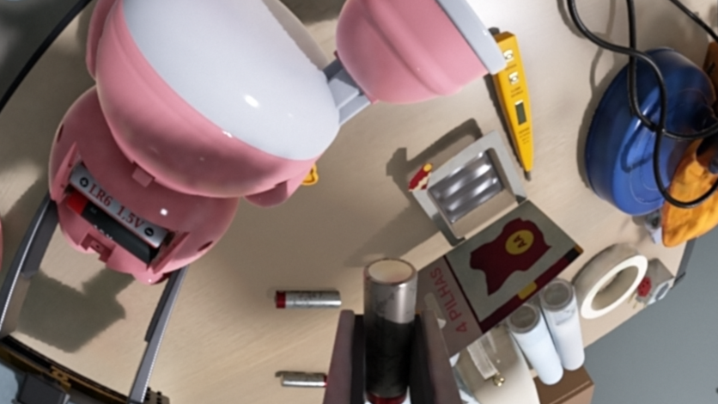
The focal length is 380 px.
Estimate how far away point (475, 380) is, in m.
0.378
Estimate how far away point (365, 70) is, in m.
0.084
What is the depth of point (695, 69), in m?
0.196
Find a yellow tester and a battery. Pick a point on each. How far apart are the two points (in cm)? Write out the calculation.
Yellow tester: pixel (514, 107), depth ≈ 21.4 cm
Battery: pixel (381, 303), depth ≈ 9.4 cm
Gap across the image ≈ 12.7 cm
Depth gap = 21.4 − 9.4 = 12.0 cm
Distance = √(gap across the image² + depth gap²) = √(12.7² + 12.0²) = 17.5 cm
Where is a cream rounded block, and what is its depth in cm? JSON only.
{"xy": [495, 358], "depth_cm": 37.9}
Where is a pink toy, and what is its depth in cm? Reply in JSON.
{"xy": [188, 111], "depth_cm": 7.9}
